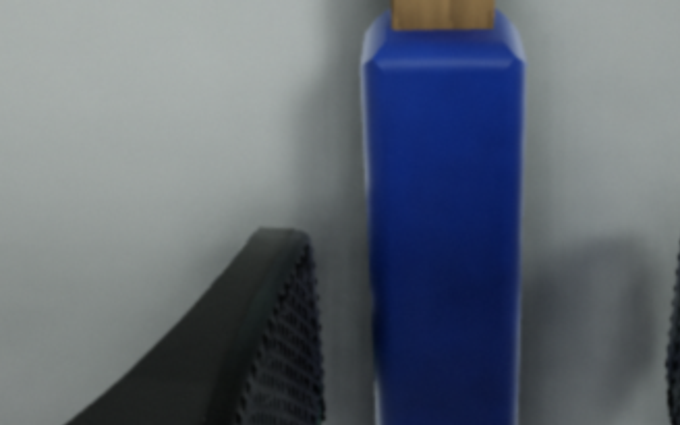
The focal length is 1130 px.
Can you tell how far point x=150, y=212 is from the camera?
A) 35mm
B) 69mm
C) 17mm
D) 136mm

D

need distance point x=289, y=79 to point x=600, y=189
A) 116mm
B) 38mm
C) 80mm
D) 55mm

B

Where along the depth axis is point x=289, y=79, counting from the camera?
A) 264mm
B) 129mm

B

hey which is further back, point x=399, y=144 or point x=73, y=127
A) point x=399, y=144
B) point x=73, y=127

B

Could you estimate how far point x=409, y=233 is from the camera?
A) 522mm
B) 243mm
C) 114mm

C

Can you tell how far point x=600, y=189 is from the camera?
A) 131mm
B) 31mm
C) 64mm
D) 269mm

A

What's the spatial distance between point x=73, y=127 and point x=409, y=233?
A) 14mm
B) 25mm
C) 43mm
D) 8mm

C

Please give distance of point x=440, y=21 from point x=150, y=212.
A) 45mm
B) 204mm
C) 96mm
D) 21mm

A

